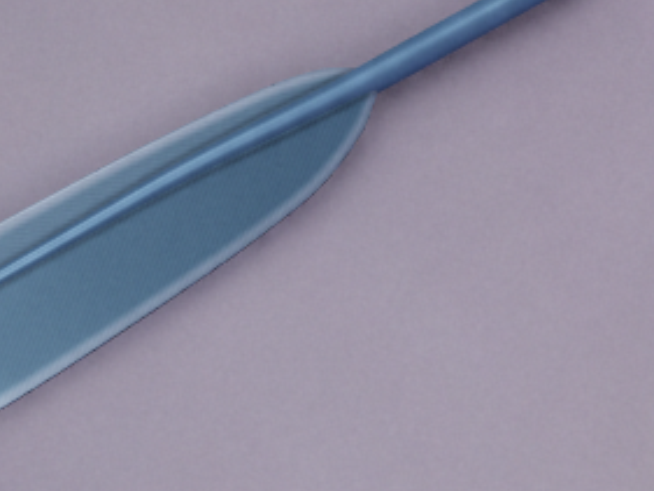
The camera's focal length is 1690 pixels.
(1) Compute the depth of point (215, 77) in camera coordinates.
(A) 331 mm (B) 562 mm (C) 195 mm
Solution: (A) 331 mm
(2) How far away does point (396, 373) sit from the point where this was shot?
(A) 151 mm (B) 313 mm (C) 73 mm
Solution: (B) 313 mm
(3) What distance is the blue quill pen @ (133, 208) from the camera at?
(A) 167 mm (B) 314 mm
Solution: (B) 314 mm
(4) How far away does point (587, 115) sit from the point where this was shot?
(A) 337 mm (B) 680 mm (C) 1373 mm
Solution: (A) 337 mm
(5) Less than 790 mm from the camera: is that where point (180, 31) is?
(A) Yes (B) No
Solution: (A) Yes
